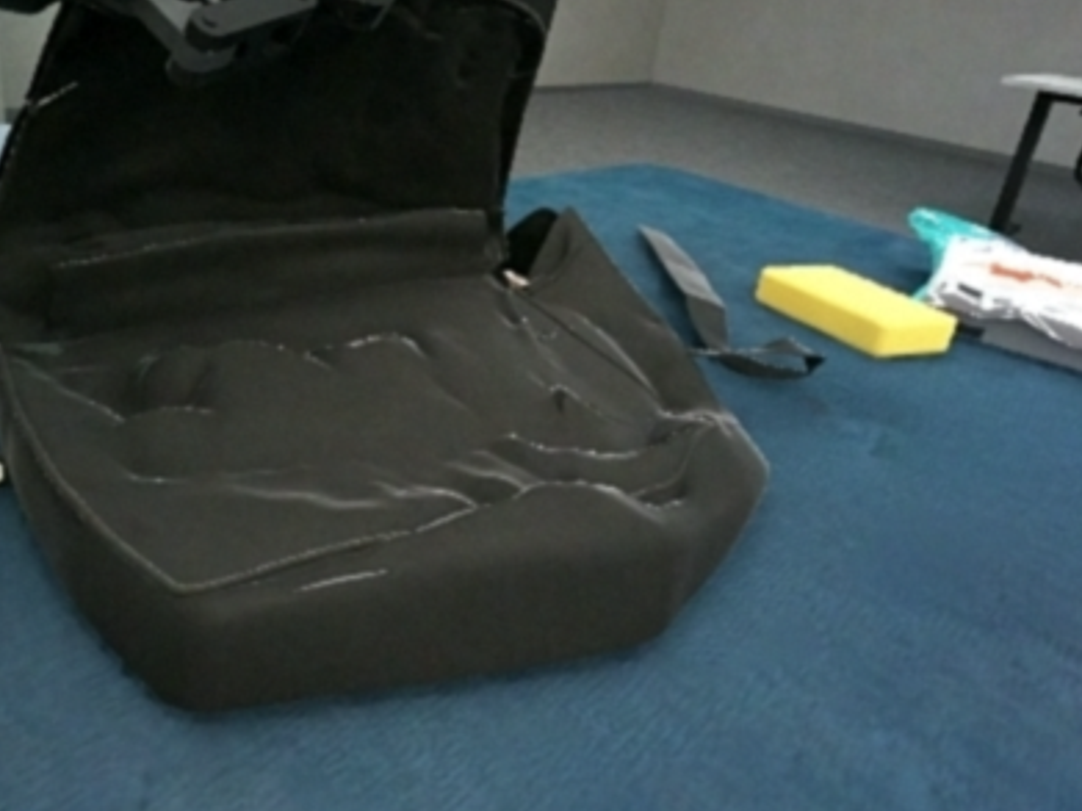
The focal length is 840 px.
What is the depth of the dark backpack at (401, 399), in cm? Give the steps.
Actual span ~ 33.5 cm
Opposite edges: (25, 97), (675, 618)
Span in pixels = sqrt((675 - 25)**2 + (618 - 97)**2) = 833 px
Depth = focal length * actual span / span in pixels = 840 * 33.5 / 833 = 33.8 cm
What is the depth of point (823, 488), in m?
0.41
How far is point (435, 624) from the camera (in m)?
0.27
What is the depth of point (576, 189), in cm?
90.5
